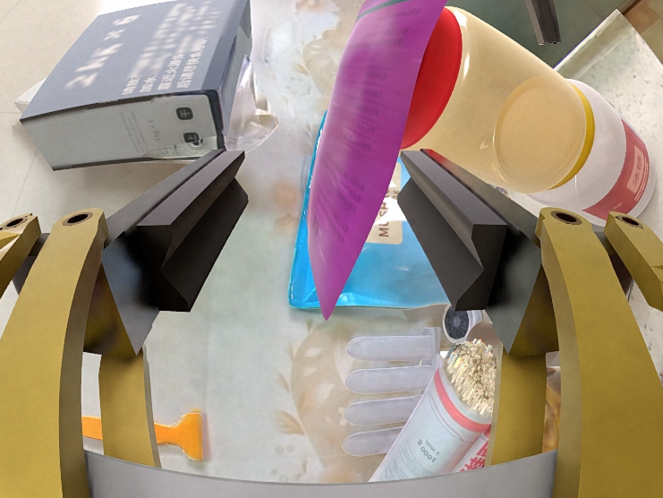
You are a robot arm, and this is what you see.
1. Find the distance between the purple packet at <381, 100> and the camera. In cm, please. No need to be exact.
~17 centimetres
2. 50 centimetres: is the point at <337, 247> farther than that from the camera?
Nope
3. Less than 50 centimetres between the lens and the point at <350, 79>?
Yep
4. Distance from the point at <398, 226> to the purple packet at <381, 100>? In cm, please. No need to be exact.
~28 centimetres
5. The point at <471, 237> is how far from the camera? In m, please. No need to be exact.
~0.06 metres
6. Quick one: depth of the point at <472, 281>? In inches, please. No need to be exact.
~3 inches
